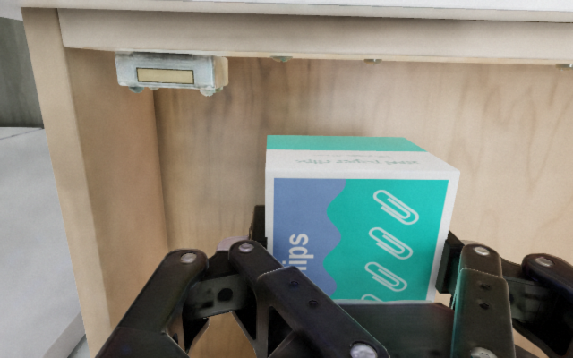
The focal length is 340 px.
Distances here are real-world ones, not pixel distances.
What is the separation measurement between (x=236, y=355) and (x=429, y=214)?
215 mm

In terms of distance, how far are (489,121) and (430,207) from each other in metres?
0.126

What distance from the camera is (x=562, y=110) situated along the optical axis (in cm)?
21.6

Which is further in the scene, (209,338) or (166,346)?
(209,338)

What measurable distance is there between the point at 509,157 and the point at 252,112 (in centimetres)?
17.0

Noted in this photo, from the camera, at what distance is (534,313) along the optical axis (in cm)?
11.6

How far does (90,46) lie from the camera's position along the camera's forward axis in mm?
123

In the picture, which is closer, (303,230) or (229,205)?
(303,230)

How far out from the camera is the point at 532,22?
0.123 meters

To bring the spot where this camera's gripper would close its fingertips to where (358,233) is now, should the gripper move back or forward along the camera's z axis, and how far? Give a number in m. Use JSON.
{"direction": "back", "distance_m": 0.042}

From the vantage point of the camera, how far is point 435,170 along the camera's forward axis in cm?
12.4

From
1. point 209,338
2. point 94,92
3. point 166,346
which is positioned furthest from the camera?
point 209,338

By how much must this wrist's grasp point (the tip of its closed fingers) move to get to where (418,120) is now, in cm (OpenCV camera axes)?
(5.8, -5.7, 4.5)

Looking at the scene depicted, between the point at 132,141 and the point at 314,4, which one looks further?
the point at 132,141

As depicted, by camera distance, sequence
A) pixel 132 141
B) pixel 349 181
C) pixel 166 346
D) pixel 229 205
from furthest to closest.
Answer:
pixel 229 205 → pixel 132 141 → pixel 349 181 → pixel 166 346

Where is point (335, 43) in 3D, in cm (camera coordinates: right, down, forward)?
(1.8, -4.9, 12.4)

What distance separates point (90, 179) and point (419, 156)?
13.7 cm

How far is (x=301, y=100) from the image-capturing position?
21.2cm

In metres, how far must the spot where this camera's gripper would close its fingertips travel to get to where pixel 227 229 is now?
0.096

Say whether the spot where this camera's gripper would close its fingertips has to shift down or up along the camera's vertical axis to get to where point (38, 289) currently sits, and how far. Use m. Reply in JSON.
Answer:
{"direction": "down", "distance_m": 0.058}

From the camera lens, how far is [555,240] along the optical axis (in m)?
0.244

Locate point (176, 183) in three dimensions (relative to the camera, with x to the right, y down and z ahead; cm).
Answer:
(-7.3, 0.3, 22.8)

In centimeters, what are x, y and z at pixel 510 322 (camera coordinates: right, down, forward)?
(5.4, 3.4, 8.2)

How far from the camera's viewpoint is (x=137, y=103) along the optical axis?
18.7cm

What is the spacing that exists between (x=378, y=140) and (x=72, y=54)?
0.443 ft

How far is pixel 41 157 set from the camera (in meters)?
0.573

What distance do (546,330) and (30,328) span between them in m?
0.259
